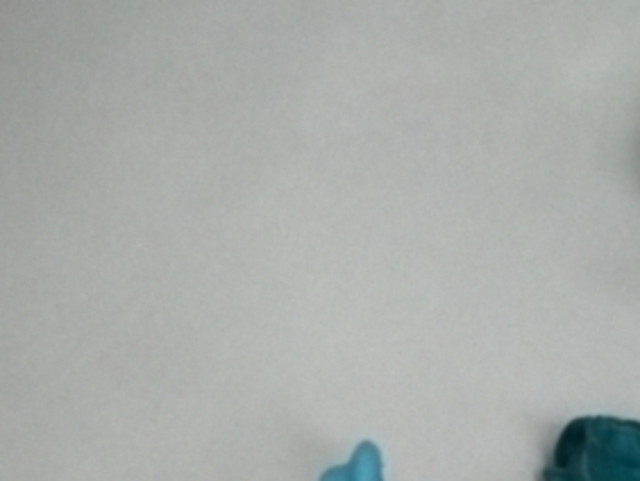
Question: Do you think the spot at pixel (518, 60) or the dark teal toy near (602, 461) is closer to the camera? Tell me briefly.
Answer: Closer: the dark teal toy near (602, 461)

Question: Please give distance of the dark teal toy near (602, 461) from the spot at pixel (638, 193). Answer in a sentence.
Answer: It comes to 0.177 m.

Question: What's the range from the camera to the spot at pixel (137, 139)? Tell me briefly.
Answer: 0.516 m, roughly.

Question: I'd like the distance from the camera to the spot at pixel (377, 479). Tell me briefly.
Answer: Close to 0.143 m.

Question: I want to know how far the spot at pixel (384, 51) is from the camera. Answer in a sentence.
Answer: The depth is 0.476 m.

